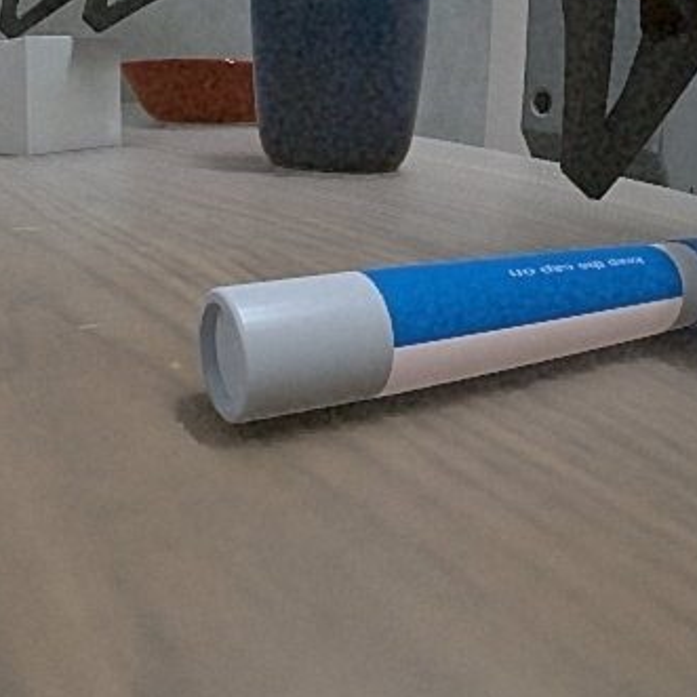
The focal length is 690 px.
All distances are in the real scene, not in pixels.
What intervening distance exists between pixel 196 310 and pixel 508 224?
13.0 centimetres

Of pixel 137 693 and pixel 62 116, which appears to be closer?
pixel 137 693

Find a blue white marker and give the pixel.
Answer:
[544,297]

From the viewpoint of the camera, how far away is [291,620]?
53mm

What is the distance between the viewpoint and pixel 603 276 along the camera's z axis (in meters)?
0.10

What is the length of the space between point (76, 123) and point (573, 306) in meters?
0.33

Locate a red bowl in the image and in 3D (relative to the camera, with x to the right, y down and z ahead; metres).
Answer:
(215, 89), at (-0.102, -0.208, 0.516)

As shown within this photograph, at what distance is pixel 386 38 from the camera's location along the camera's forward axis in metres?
0.27

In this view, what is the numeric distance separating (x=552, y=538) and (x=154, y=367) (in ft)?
0.20

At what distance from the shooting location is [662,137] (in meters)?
0.59

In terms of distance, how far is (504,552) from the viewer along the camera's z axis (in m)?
0.06

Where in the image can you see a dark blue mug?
(319, 60)

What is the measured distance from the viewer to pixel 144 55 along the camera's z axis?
105.3cm

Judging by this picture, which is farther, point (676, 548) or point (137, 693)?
point (676, 548)

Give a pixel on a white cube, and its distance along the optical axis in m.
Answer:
(49, 114), 0.330 m

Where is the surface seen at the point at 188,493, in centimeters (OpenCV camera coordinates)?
(-1.6, 1.5, 6.8)

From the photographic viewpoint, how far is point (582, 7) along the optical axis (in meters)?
0.13

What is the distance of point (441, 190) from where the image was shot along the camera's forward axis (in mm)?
274

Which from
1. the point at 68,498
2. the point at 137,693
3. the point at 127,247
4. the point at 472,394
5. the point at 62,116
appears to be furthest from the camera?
the point at 62,116

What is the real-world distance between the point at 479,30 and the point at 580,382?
5.221 feet

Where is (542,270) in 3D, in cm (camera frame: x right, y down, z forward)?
(2.9, -1.1, 9.9)
